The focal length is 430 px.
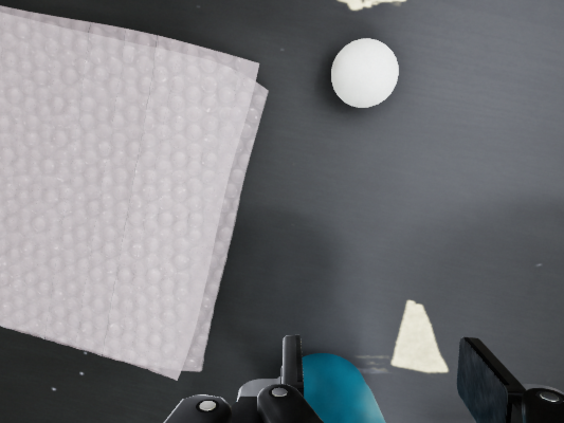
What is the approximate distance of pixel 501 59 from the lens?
268 millimetres

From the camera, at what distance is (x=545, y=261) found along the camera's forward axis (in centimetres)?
28.8

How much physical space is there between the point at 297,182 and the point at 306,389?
12.9cm

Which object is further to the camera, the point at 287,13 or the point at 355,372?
the point at 355,372

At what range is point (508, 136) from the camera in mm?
276

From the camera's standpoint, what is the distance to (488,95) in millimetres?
272

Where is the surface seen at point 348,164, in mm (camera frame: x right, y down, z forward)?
(44, -31, 284)

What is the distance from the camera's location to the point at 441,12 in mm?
265

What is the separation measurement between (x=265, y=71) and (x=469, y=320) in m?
0.217

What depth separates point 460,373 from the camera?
157 mm

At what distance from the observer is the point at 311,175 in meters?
0.286

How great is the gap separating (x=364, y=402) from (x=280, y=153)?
16.0cm

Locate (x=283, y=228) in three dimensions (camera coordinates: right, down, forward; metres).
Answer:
(0.001, 0.012, 0.293)

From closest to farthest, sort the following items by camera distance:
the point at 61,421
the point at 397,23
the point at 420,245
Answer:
1. the point at 397,23
2. the point at 420,245
3. the point at 61,421

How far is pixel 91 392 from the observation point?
0.323 meters

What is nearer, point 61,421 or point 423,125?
point 423,125

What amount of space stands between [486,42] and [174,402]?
326 millimetres

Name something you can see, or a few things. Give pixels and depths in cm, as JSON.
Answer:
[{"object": "white ball", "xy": [350, 71], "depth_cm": 23.9}]
